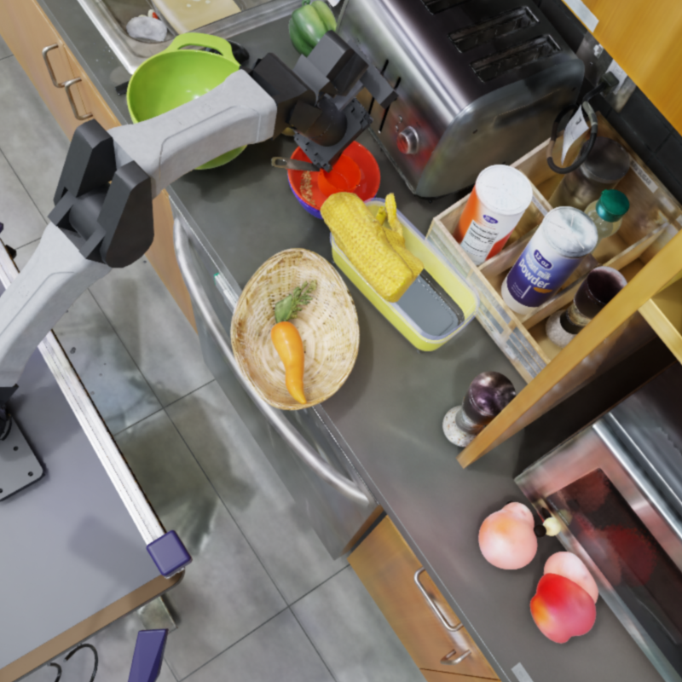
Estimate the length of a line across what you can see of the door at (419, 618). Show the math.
Real size ≈ 29.7 cm
Edge pixels: (365, 538), (457, 673)
Apparent size = √((457 − 365)² + (673 − 538)²) = 163 px
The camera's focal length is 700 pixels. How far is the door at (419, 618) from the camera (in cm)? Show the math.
Distance = focal length × real size ÷ apparent size = 700 × 29.7 ÷ 163 = 127.5 cm
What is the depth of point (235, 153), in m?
1.046
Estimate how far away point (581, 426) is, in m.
1.050
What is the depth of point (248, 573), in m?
1.736
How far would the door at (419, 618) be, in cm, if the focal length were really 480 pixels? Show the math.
Distance = focal length × real size ÷ apparent size = 480 × 29.7 ÷ 163 = 87.5 cm
